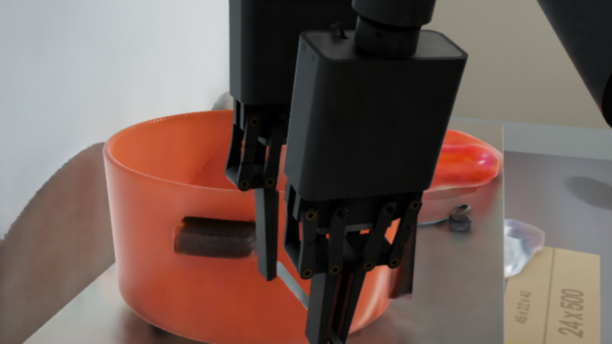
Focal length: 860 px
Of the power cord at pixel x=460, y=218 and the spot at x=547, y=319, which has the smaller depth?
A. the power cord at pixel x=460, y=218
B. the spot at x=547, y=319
A
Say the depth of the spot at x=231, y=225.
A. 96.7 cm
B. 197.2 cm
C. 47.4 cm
A
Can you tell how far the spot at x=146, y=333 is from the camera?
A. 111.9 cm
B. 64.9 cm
A
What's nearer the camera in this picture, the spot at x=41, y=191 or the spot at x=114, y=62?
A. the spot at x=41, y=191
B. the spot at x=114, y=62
A
